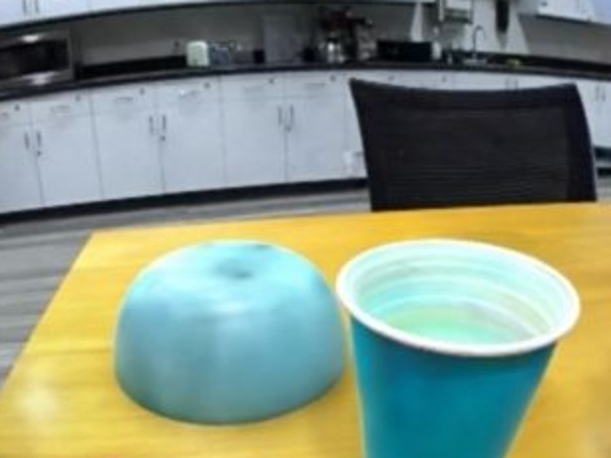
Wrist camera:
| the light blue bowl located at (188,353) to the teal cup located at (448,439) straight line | 16.2 cm |
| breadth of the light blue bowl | 15.3 cm |
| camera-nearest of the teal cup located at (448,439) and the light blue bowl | The teal cup |
